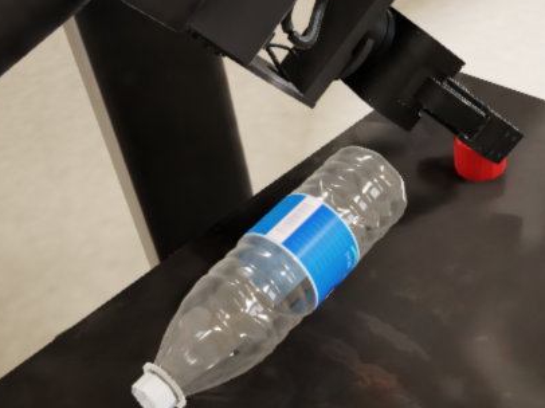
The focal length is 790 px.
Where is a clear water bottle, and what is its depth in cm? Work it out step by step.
Pixel: (304, 228)
Endpoints: (231, 250), (301, 320)
Apparent size = √((301 - 231)² + (320 - 250)²) = 99 px
Physical size ≈ 5.9 cm
Distance = focal length × physical size / apparent size = 790 × 5.9 / 99 = 47.1 cm
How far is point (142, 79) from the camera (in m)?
0.885
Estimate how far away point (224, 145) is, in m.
0.979
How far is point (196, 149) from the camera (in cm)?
96.6
